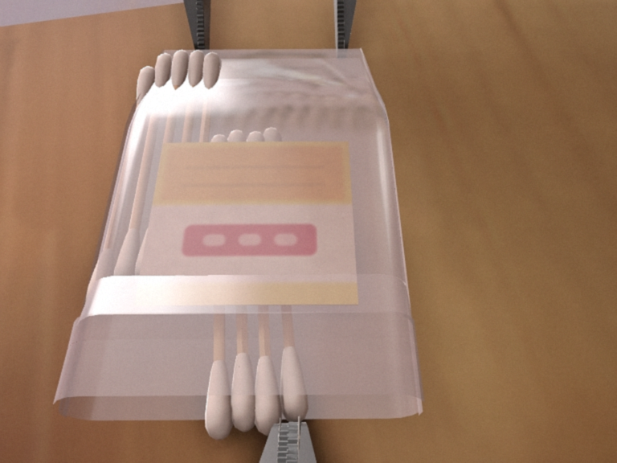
**Is the surface at (x=581, y=279) set back farther from the camera than the surface at (x=557, y=456)? Yes or no?**
yes

**How much is the distance from the surface at (x=557, y=456) to the clear bag at (x=210, y=284), in centimeters? Number only.**
6.7

**depth of the clear bag at (x=210, y=284)
(in centimeters) Number only.**
11.4

**Please determine how far apart the surface at (x=425, y=328) and the surface at (x=581, y=279) are. (in centimeters) Number only.**
3.5

**Where along the depth axis is the surface at (x=398, y=132), counting from the camera, in centimeters? Number only.**
15.0

**Say the depth of the surface at (x=425, y=328). (in centimeters) Number only.**
11.9

**Depth to the surface at (x=42, y=300), please. (in centimeters) Number only.**
12.3

